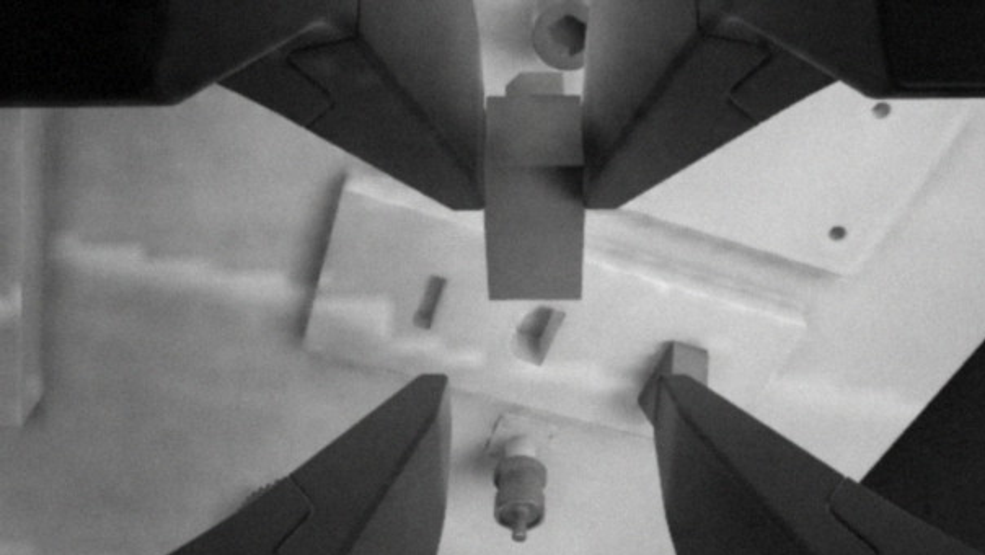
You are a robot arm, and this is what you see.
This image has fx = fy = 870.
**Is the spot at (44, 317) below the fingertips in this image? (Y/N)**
N

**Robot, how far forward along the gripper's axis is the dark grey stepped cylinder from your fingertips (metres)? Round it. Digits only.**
0.08

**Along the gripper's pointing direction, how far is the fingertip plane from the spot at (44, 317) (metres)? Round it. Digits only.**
0.09

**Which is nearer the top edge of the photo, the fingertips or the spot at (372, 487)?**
the fingertips

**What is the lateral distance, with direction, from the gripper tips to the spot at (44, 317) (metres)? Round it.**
0.13 left

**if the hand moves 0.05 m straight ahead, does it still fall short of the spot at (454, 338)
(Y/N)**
Y

